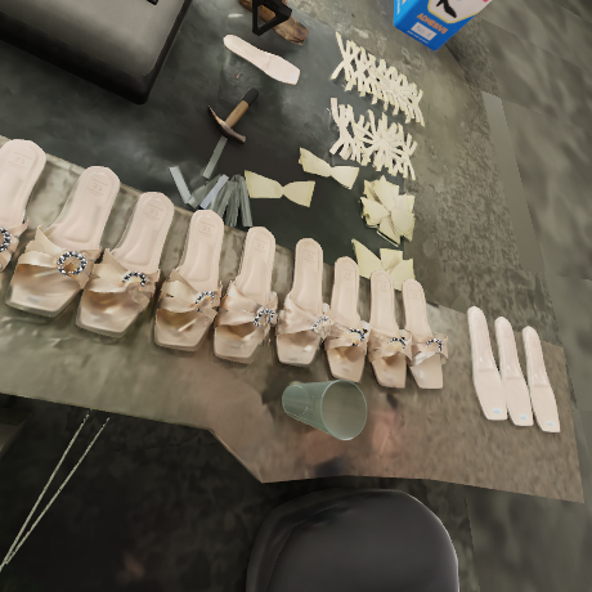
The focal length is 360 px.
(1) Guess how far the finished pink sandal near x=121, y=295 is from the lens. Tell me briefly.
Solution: Roughly 53.2 centimetres from the viewpoint.
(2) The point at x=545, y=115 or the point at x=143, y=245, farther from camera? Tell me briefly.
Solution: Farther: the point at x=545, y=115
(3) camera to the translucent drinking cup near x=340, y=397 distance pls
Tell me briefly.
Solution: Depth: 61.3 centimetres.
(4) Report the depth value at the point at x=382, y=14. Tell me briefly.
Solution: The depth is 134.1 centimetres.
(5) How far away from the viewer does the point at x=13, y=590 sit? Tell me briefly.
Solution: 57.4 centimetres from the camera.
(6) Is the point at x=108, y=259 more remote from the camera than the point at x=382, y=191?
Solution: nope
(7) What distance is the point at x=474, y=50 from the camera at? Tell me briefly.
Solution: Its depth is about 160.6 centimetres.
